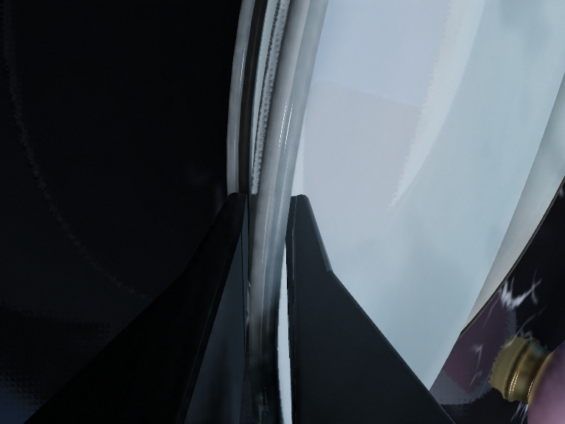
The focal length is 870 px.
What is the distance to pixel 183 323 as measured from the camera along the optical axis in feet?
0.381

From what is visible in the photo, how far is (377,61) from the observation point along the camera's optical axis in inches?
7.78

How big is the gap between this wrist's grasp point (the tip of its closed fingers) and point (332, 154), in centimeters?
4.0

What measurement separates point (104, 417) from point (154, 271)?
0.106m

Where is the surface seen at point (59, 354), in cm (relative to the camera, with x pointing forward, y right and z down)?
(18.8, -4.8, 3.0)

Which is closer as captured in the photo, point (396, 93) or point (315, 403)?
point (315, 403)

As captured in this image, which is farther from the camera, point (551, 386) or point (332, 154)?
point (551, 386)

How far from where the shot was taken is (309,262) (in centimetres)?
12.9

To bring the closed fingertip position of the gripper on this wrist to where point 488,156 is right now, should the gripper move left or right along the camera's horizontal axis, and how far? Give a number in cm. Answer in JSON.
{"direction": "right", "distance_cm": 7.3}

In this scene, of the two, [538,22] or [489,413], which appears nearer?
[538,22]

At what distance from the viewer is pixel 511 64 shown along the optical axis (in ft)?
0.964

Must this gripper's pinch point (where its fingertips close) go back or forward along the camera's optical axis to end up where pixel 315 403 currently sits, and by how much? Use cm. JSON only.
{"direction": "back", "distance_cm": 5.9}

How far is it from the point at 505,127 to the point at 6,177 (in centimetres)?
19.1

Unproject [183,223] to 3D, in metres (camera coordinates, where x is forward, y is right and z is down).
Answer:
(0.206, -0.023, 0.003)

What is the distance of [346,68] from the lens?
0.596 ft

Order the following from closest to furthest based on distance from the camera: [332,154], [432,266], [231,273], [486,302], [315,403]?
[315,403] → [231,273] → [332,154] → [432,266] → [486,302]

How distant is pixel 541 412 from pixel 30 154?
0.405 m

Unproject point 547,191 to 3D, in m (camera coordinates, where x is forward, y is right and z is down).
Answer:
(0.328, 0.101, -0.008)

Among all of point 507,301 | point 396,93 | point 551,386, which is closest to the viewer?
point 396,93

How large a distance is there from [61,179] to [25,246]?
0.048 ft

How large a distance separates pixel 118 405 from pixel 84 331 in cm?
9.4

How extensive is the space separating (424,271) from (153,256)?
104 millimetres

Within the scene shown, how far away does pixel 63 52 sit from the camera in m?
0.159

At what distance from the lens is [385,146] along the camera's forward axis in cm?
22.4

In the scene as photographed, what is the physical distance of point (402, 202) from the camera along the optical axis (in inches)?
10.05

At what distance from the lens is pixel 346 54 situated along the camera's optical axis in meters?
0.179

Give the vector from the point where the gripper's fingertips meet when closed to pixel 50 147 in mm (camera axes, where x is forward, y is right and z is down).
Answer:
(6, -42, -21)
